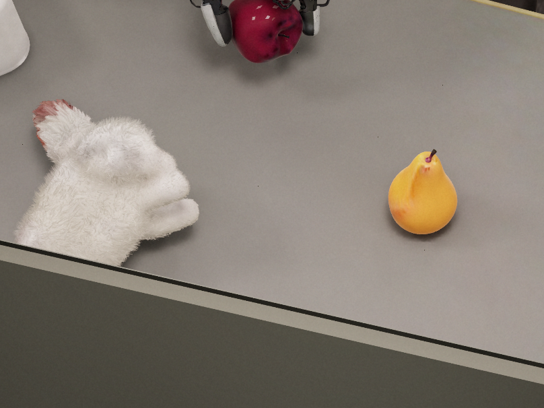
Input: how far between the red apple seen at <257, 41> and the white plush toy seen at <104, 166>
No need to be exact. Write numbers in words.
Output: Twenty-five centimetres.
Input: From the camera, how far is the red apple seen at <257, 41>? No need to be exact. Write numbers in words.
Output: Two hundred sixty-three centimetres.
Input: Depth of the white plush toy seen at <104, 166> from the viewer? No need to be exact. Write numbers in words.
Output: Two hundred forty-eight centimetres.
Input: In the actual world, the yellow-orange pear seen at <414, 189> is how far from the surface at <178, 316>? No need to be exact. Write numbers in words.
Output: Sixty-one centimetres.
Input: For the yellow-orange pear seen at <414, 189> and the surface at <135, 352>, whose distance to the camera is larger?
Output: The yellow-orange pear seen at <414, 189>.
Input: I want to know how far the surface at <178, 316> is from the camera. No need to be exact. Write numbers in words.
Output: One hundred ninety-eight centimetres.
